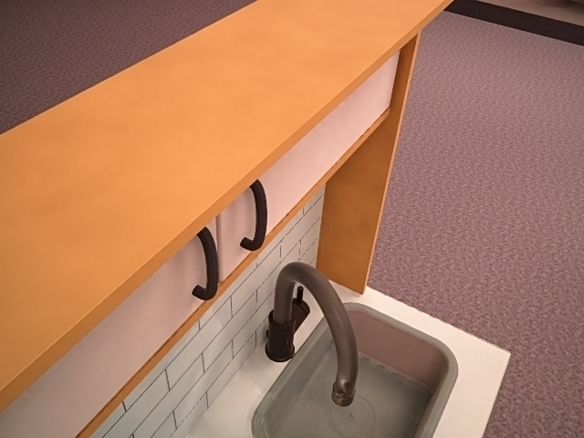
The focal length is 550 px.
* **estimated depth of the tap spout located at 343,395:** 550 millimetres
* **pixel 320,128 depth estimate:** 433 millimetres
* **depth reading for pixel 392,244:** 1783 millimetres
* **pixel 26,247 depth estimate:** 209 millimetres
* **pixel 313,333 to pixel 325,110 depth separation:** 406 millimetres
